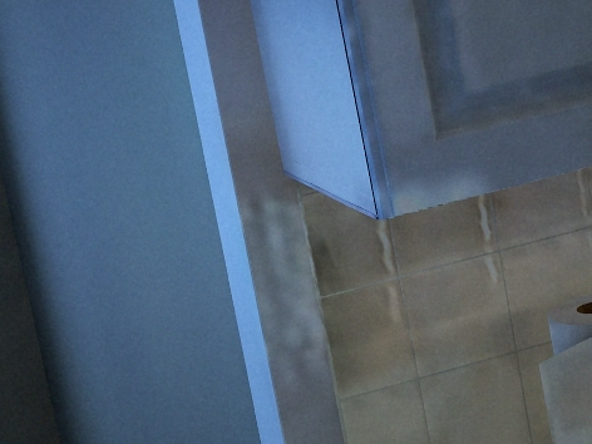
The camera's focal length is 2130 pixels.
What distance is the surface at (477, 181) from the camera at? (in m) Tell me briefly.
1.87 metres from the camera.
What's the depth to the surface at (241, 348)? (in m) Answer in a sentence.
The surface at (241, 348) sits about 2.30 metres away.
How far away from the viewer does the surface at (464, 40) sit? (in m) Tell me briefly.
Somewhere near 1.85 metres.
